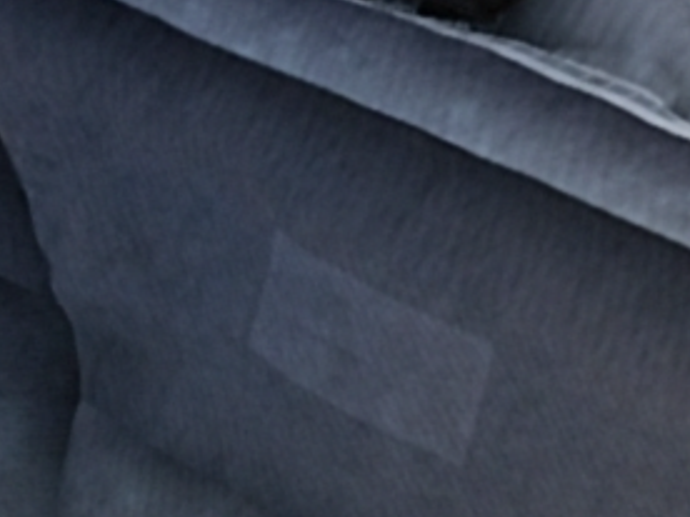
In this image, which is closer: point (21, 325) or point (553, 231)?
Point (553, 231)
In this image, which is closer: point (73, 393) or point (631, 433)?
Point (631, 433)
I'm wondering how far point (73, 393) is from point (186, 228). Use m.
0.035 m
How much distance separates the camera from point (46, 435) (m)?
0.393 m
Give the depth of point (358, 385) relative to the camera. Use m.
0.360 m
dist point (21, 325) to point (553, 231) (m)?
0.077 m
